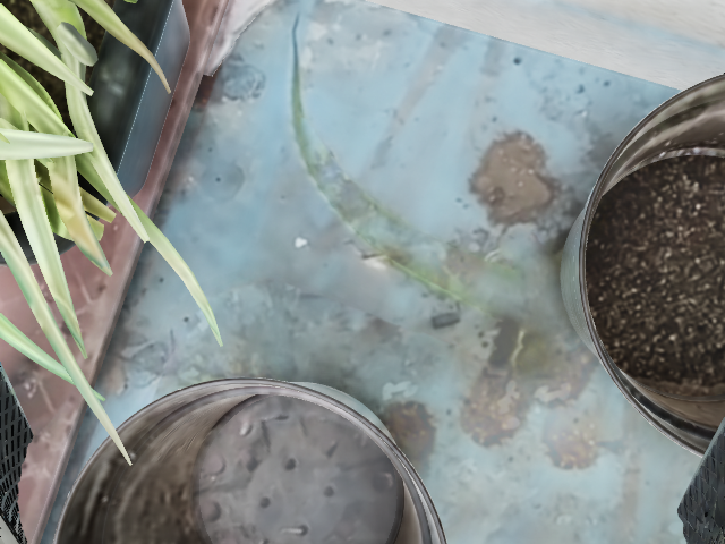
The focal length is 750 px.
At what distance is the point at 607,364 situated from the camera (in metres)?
0.288

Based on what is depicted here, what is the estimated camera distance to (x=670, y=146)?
0.364m

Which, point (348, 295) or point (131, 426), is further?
point (348, 295)

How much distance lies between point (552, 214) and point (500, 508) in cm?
17.0

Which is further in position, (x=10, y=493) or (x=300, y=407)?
(x=300, y=407)

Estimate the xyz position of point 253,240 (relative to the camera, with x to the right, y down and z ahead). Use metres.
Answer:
(-0.064, -0.018, 0.439)

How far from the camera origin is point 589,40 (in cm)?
65.8

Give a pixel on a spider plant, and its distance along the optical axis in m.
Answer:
(27, 281), 0.268 m

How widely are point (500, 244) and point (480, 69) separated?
0.332 ft

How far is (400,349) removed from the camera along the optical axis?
0.433 m

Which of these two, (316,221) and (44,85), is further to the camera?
(316,221)

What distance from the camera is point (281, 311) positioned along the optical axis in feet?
1.436

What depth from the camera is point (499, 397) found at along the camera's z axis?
429 millimetres

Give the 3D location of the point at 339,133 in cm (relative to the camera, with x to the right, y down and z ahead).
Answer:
(-1.4, -8.1, 43.7)

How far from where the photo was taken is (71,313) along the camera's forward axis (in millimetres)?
270

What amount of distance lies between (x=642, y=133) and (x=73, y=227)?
0.225 metres

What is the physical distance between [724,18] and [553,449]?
0.337m

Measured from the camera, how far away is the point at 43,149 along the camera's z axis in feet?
0.871
